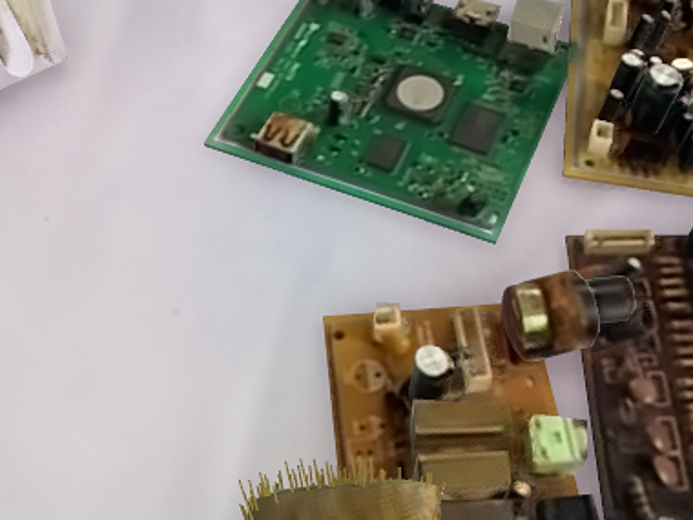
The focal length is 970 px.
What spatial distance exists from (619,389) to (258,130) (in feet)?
0.456

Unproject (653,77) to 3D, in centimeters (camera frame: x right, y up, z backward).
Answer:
(9.4, 5.6, -30.1)

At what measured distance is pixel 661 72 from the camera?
30.2cm

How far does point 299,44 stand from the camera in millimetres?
342

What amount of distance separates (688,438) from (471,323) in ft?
0.212

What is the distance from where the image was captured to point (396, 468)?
0.850 feet

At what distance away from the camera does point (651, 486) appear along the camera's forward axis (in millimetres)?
258

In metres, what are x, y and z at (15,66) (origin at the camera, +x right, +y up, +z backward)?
(-0.099, 0.058, -0.287)

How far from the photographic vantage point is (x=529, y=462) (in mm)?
255

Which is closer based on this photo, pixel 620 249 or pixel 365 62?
pixel 620 249

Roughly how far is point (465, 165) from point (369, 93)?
43 millimetres

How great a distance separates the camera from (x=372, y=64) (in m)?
0.337

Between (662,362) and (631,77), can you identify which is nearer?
(662,362)

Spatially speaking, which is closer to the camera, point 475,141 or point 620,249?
point 620,249

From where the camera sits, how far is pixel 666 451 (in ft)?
0.863

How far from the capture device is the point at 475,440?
247mm

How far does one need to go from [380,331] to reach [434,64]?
0.109 m
